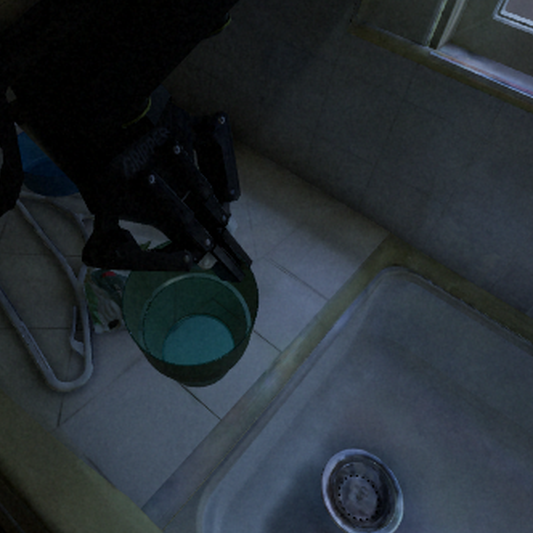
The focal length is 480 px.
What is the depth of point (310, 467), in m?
0.643
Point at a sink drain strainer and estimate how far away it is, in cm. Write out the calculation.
Location: (350, 484)
Opposite edges: (342, 515), (381, 475)
Size in the image = √((381 − 342)² + (515 − 475)²) = 56 px
True size ≈ 7.6 cm
Depth = focal length × true size ÷ size in the image = 480 × 7.6 ÷ 56 = 65.1 cm
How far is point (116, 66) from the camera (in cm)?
15.8
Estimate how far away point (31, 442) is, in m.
0.433
